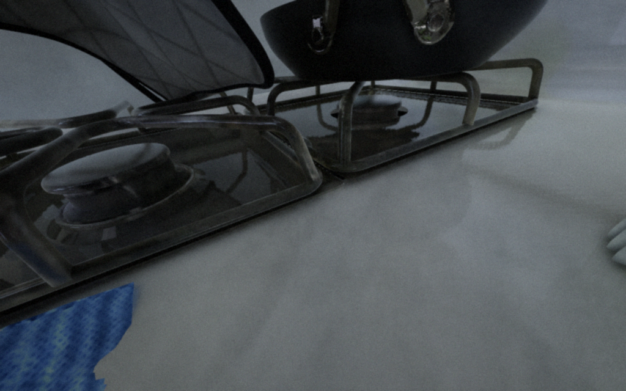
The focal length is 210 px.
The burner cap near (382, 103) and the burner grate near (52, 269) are 23.1 cm apart.
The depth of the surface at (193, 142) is 24.7 cm.
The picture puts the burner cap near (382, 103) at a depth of 20.5 cm.
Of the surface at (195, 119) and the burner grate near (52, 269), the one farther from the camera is the surface at (195, 119).
